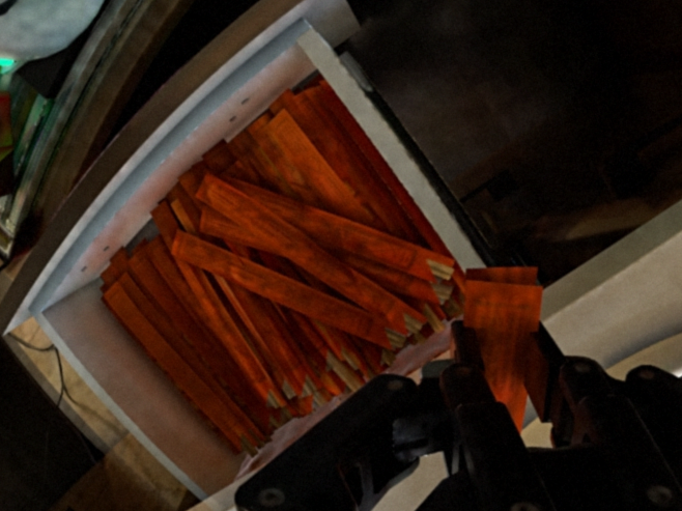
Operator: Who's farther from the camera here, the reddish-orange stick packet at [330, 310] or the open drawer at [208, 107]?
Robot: reddish-orange stick packet
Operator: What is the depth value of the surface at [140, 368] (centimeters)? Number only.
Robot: 45.1
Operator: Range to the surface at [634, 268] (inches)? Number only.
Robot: 9.3
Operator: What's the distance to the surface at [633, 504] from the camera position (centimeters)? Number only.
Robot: 6.1
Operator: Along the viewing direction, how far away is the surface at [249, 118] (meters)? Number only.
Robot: 0.401
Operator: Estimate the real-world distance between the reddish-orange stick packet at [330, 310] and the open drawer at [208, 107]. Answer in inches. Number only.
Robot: 7.6
